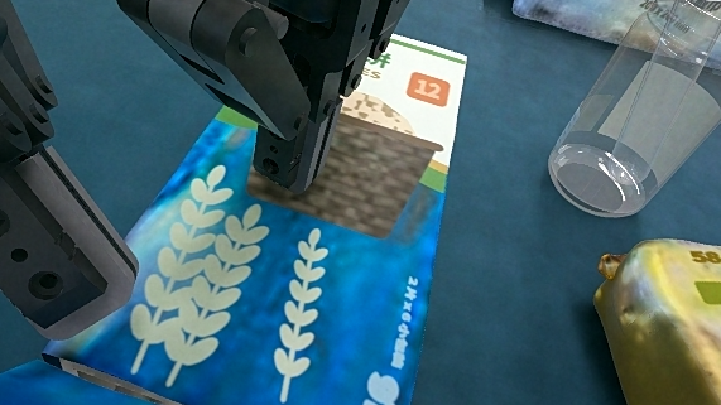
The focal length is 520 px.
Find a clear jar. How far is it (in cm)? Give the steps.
Location: (650, 73)
Edges: (589, 213), (715, 17)
Apparent size = √((715 - 589)² + (213 - 17)²) = 233 px
Actual size ≈ 10.8 cm
Distance from the camera = focal length × actual size / apparent size = 520 × 10.8 / 233 = 24.1 cm
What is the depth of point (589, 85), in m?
0.38
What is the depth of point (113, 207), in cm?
23.1
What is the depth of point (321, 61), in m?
0.14
